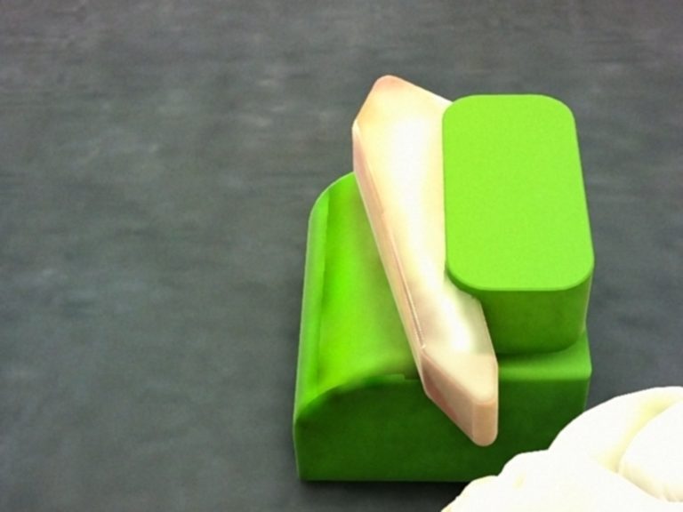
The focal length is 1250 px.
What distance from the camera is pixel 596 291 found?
0.317 meters

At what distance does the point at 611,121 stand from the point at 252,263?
0.115m

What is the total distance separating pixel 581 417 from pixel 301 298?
128 millimetres

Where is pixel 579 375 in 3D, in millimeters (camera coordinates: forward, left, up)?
(250, -48, -24)

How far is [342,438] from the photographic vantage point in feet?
0.875

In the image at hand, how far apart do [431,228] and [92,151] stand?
0.465ft

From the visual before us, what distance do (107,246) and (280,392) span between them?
0.229 ft

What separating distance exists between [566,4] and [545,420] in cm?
18.7

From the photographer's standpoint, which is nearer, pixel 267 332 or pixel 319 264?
pixel 319 264

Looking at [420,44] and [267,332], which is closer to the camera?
[267,332]

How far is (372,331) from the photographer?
26.1 cm

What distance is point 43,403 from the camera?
0.299 meters

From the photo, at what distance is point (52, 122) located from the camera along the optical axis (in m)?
0.372

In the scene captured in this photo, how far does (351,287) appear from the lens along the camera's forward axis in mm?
272

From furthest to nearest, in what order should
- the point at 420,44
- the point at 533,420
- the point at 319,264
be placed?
the point at 420,44
the point at 319,264
the point at 533,420

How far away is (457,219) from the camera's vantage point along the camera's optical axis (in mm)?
254

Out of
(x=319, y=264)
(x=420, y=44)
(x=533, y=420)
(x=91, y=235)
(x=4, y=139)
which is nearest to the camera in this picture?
(x=533, y=420)

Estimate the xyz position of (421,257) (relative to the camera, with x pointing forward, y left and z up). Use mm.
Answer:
(251, -16, 0)

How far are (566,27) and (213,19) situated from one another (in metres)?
0.113

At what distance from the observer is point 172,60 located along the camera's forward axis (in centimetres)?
39.1

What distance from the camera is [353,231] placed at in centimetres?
28.4

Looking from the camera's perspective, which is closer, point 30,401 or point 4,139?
point 30,401

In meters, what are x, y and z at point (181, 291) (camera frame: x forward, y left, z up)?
(0.323, 0.041, -0.009)
